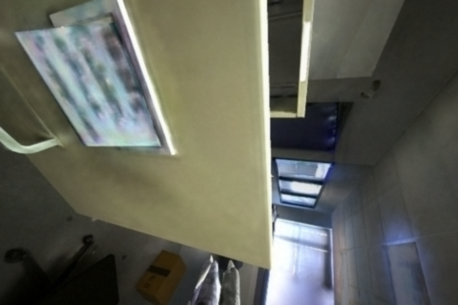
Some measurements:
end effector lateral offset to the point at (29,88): left 6.4 inches
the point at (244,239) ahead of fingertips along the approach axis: 2.2 inches
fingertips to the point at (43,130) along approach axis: 2.5 inches
